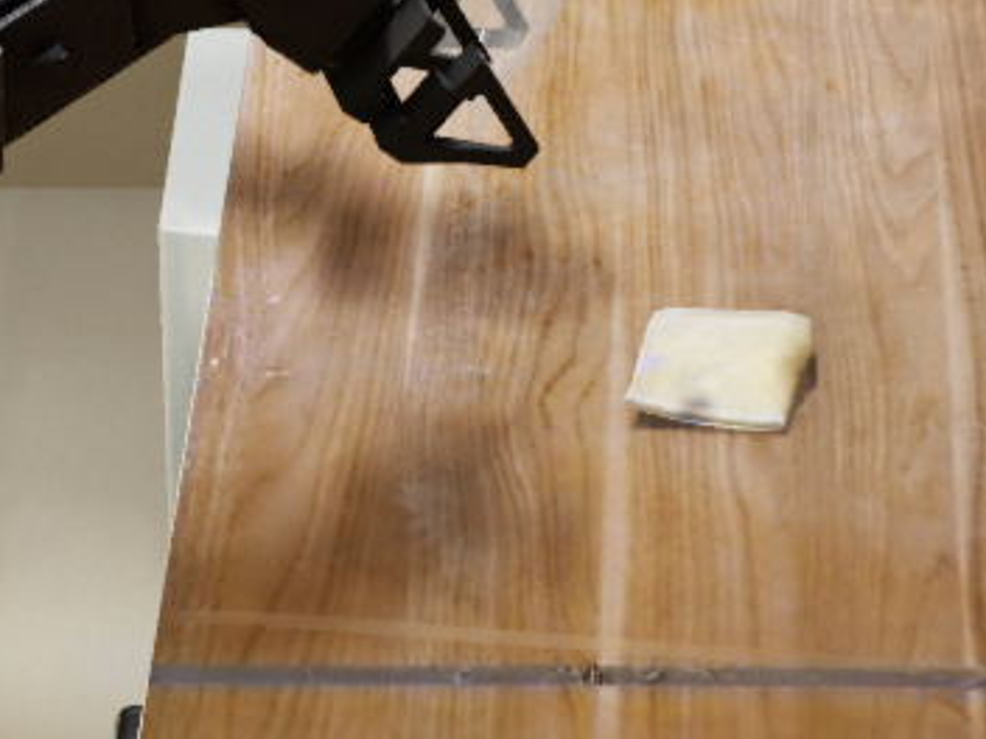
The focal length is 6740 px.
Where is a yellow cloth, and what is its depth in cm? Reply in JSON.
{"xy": [757, 351], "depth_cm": 346.1}
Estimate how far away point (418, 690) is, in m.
3.187
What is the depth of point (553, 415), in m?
3.437
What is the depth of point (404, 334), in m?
3.525
